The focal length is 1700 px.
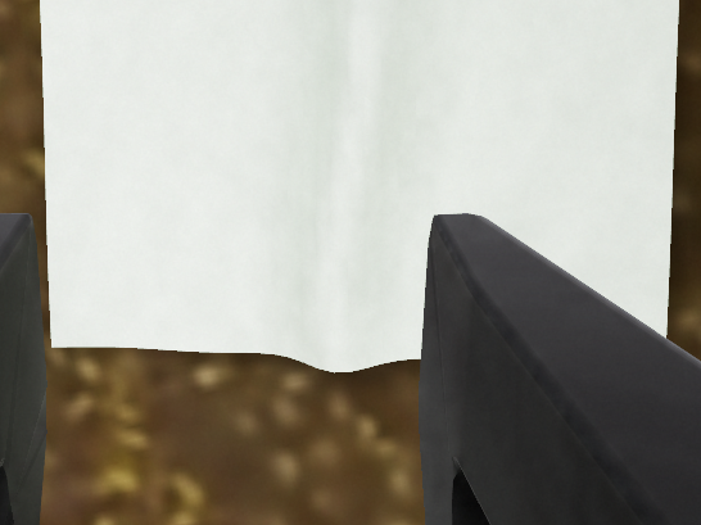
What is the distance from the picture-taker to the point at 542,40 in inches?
7.87

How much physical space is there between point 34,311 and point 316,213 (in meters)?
0.11

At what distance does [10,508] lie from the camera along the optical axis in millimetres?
84

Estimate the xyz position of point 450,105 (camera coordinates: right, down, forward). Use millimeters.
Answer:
(12, -19, 203)

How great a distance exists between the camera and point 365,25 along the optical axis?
0.625ft

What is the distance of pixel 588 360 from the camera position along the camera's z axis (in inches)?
2.55

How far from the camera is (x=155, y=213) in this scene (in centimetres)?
20.9

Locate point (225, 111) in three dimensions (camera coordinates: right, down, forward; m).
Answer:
(-0.015, -0.018, 0.205)

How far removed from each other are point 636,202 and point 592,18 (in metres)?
0.02

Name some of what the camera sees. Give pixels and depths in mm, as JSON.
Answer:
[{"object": "white rectangular sheet", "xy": [175, 89], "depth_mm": 204}]

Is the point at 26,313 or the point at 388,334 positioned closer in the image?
the point at 26,313

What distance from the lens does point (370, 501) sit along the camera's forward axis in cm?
22.2

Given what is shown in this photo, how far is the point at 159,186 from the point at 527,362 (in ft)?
0.48

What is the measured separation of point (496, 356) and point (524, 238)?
137mm

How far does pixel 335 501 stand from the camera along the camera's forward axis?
0.22m

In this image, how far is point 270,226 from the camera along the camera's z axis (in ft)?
0.68
